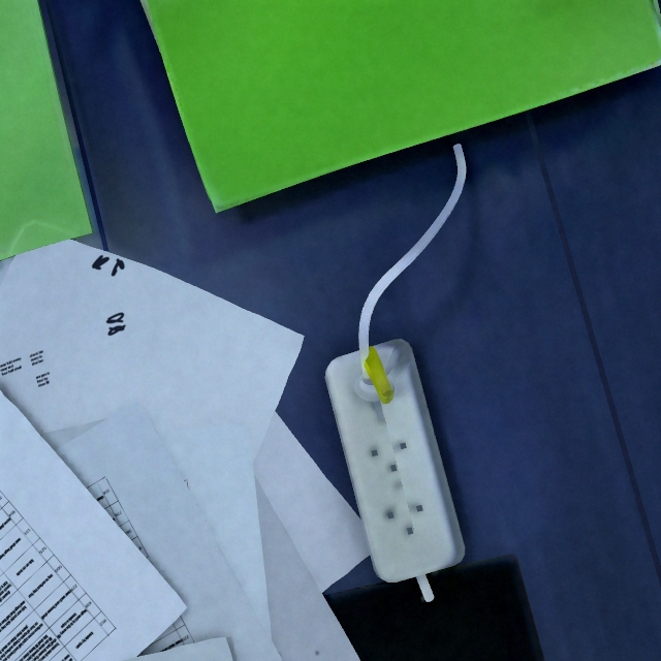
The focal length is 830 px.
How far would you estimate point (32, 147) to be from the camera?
58.7cm

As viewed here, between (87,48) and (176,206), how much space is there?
0.133 m

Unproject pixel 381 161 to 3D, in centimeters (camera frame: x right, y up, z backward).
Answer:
(3.4, 11.4, -55.7)

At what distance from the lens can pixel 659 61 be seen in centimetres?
51.3

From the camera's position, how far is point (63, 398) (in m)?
0.574

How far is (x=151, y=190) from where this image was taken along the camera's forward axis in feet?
1.890

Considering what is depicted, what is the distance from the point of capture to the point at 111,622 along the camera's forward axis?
1.804ft

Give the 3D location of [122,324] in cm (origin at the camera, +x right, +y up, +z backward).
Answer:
(-14.4, 0.4, -57.2)

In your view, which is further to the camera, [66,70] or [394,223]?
[66,70]

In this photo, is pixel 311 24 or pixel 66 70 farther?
pixel 66 70

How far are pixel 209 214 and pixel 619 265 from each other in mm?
274

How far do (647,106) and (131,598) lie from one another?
467 millimetres

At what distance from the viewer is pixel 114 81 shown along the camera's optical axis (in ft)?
1.919

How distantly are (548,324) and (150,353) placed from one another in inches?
10.53

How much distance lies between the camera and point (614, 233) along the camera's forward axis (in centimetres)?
53.5

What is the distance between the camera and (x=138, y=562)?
55.0 centimetres
